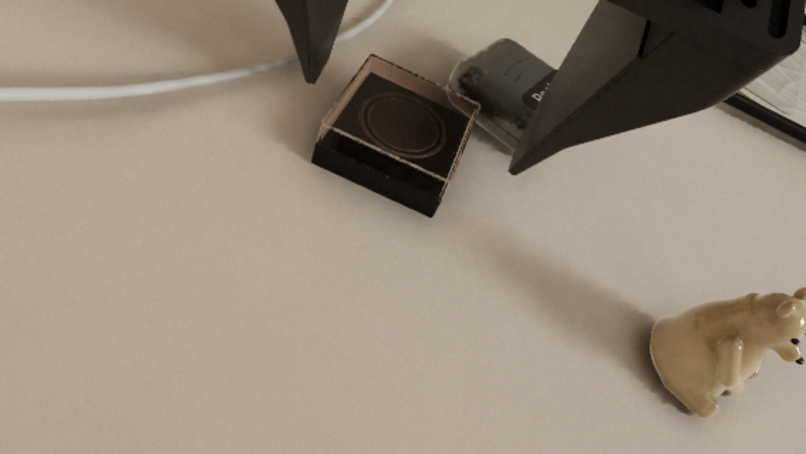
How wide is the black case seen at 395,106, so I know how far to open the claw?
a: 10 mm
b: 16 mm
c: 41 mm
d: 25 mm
c

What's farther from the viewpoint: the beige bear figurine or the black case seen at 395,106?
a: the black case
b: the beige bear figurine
a

